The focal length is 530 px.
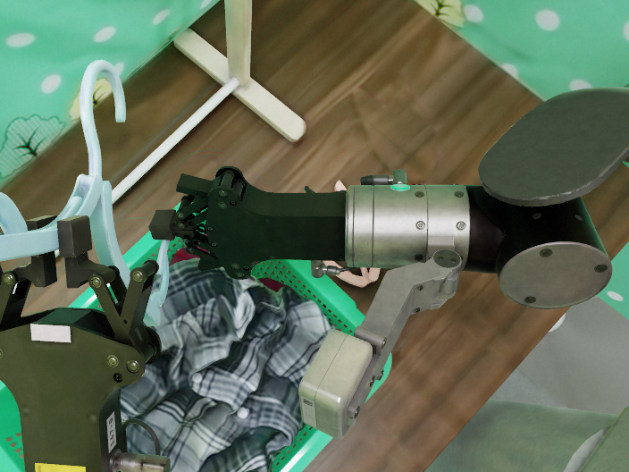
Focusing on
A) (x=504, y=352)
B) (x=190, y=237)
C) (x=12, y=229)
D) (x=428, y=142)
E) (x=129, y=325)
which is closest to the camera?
(x=12, y=229)

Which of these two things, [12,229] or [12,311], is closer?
[12,229]

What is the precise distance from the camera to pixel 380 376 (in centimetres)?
30.6

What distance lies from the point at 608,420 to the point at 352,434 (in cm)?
24.3

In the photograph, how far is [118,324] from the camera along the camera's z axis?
23.3cm

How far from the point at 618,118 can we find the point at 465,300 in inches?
14.48

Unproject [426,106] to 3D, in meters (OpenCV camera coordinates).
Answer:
(0.142, -0.170, 0.724)

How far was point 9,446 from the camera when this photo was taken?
0.470m

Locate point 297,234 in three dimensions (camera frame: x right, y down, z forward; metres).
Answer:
(-0.013, -0.001, 0.368)

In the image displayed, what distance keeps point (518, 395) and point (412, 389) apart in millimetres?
585

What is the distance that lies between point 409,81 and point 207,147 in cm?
28.2

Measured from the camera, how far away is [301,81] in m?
0.712

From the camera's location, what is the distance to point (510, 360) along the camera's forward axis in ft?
2.151

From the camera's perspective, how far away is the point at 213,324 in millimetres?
514

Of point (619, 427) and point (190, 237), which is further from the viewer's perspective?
point (619, 427)

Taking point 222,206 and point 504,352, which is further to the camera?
point 504,352

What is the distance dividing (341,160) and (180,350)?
327mm

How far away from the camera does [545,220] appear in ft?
1.089

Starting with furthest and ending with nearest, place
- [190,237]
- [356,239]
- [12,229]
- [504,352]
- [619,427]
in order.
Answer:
1. [504,352]
2. [619,427]
3. [190,237]
4. [356,239]
5. [12,229]

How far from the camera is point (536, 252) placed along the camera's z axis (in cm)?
32.3

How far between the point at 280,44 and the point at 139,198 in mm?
288

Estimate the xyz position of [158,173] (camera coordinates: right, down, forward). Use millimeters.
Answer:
(-201, -81, 657)

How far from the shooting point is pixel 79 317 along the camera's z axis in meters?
0.241
